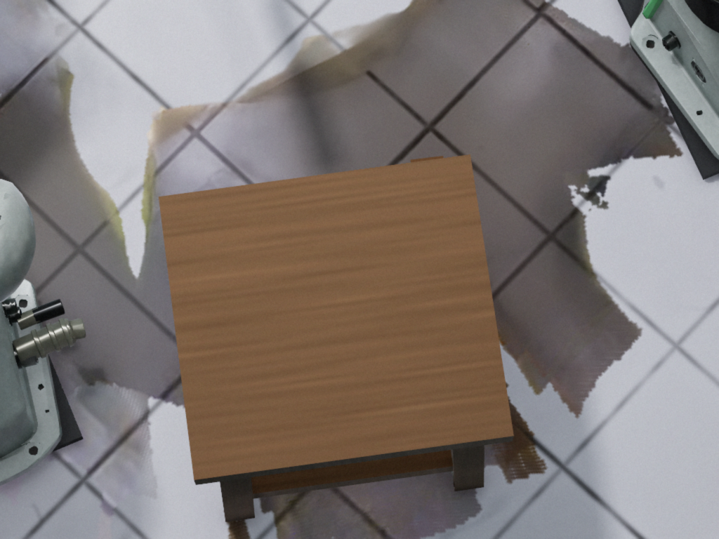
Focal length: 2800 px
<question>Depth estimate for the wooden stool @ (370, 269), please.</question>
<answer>approximately 2.20 metres</answer>
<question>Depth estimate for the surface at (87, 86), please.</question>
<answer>approximately 2.56 metres</answer>
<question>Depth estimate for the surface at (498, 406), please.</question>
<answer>approximately 2.17 metres</answer>
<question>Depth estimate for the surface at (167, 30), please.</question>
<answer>approximately 2.57 metres</answer>
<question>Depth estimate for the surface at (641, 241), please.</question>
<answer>approximately 2.52 metres</answer>
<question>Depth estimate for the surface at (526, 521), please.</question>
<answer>approximately 2.45 metres</answer>
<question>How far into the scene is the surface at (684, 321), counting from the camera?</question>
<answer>approximately 2.50 metres</answer>
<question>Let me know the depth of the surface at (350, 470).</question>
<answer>approximately 2.38 metres</answer>
